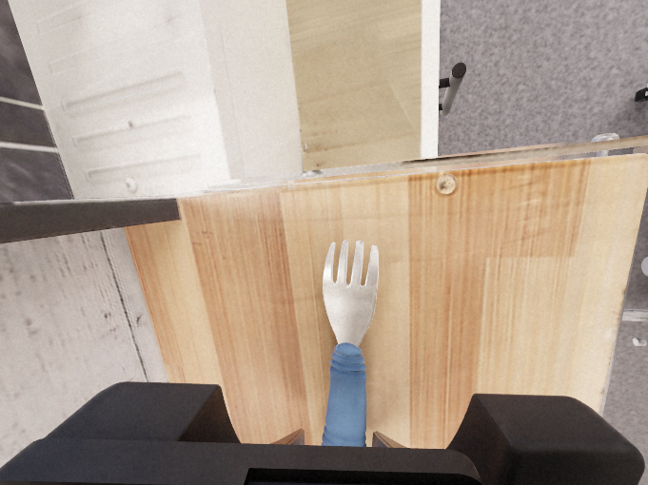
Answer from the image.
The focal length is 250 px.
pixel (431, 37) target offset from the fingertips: 6.6 centimeters to the right, 23.3 centimeters up, 11.6 centimeters forward
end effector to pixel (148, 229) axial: 4.6 centimeters
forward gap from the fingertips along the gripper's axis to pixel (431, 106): 11.5 centimeters
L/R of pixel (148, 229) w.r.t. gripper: Left
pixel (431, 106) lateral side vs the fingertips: Right
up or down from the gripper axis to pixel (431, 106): Up
